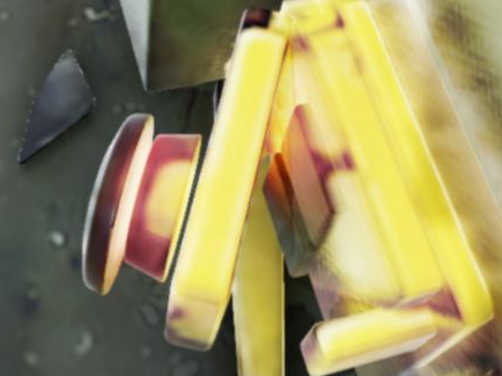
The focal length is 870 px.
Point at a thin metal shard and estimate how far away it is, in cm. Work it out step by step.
Position in the image: (53, 107)
Opposite edges: (22, 164), (83, 75)
Span in the image = √((83 - 22)² + (164 - 75)²) = 108 px
True span ≈ 3.4 cm
Depth = focal length × true span / span in the image = 870 × 3.4 / 108 = 27.4 cm
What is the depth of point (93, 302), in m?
0.239
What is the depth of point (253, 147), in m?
0.148
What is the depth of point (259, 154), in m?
0.148
